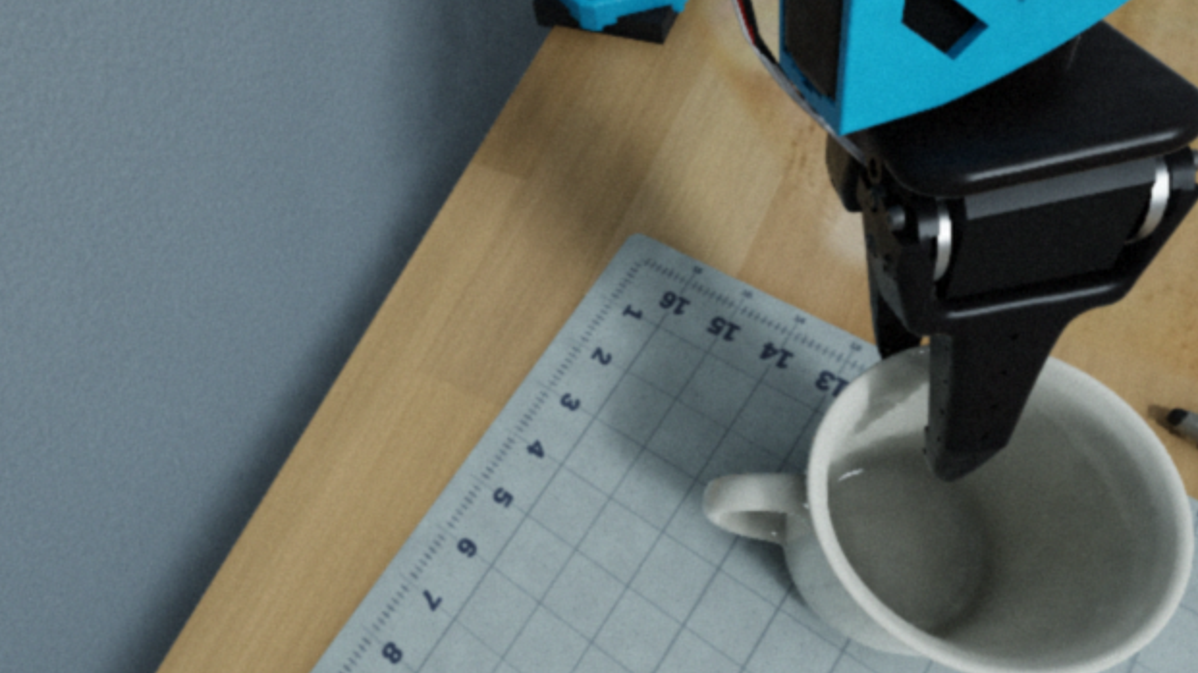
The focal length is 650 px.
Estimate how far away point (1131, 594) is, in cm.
14.6
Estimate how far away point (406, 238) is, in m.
0.569
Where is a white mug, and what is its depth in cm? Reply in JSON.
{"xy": [1060, 548], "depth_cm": 18.3}
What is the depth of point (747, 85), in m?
0.332
